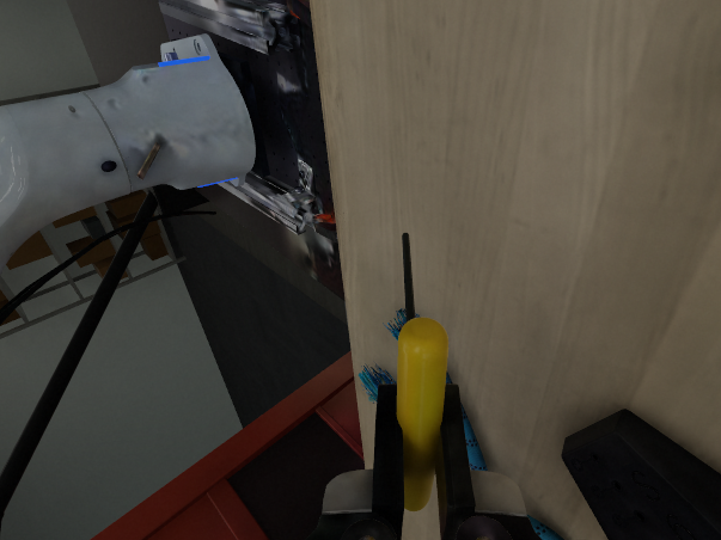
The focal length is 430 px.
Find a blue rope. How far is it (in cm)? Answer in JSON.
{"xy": [372, 387], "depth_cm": 38.5}
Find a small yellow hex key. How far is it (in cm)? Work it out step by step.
Pixel: (415, 354)
Edges: (397, 371), (445, 373)
Span in pixels = √((445 - 397)² + (373 - 371)²) = 48 px
Real span ≈ 1.2 cm
Depth = focal length × real span / span in pixels = 430 × 1.2 / 48 = 10.8 cm
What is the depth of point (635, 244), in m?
0.181
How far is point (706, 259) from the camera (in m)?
0.164
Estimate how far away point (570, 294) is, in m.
0.215
